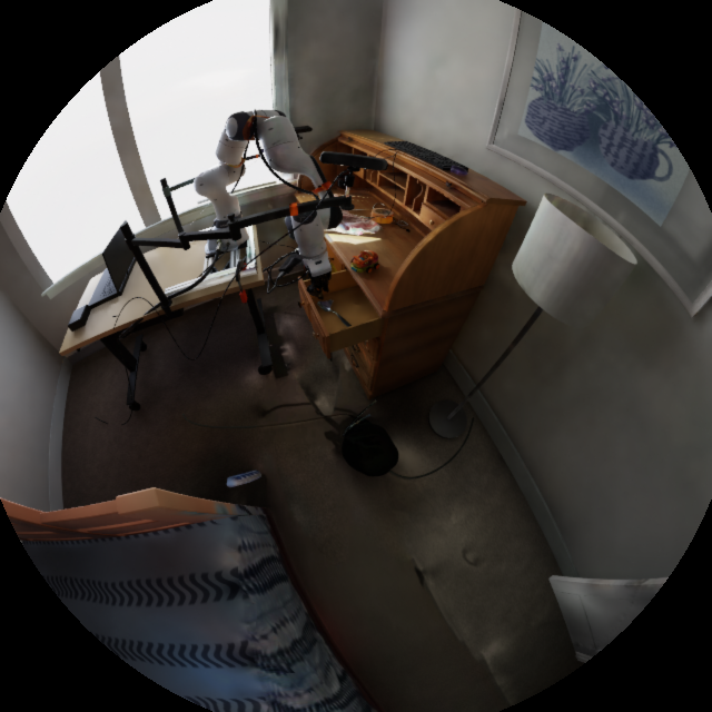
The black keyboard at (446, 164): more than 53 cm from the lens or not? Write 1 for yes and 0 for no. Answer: 1
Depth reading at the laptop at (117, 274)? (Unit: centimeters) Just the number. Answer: 88.0
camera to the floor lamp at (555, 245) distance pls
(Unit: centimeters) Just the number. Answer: 43.2
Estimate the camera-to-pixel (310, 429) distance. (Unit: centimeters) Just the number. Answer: 139.5
